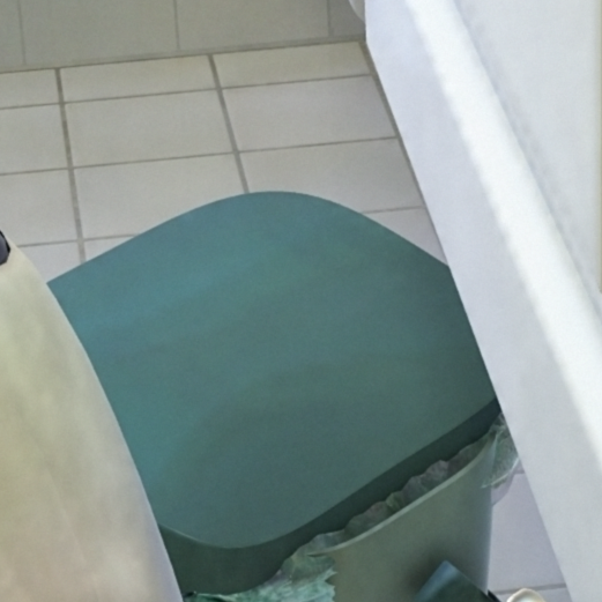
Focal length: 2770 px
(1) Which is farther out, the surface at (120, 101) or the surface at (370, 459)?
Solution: surface at (120, 101)
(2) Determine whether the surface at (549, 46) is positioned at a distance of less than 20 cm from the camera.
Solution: no
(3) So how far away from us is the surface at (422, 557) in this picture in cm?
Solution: 107.8
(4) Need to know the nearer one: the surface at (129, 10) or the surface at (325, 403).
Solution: surface at (325, 403)
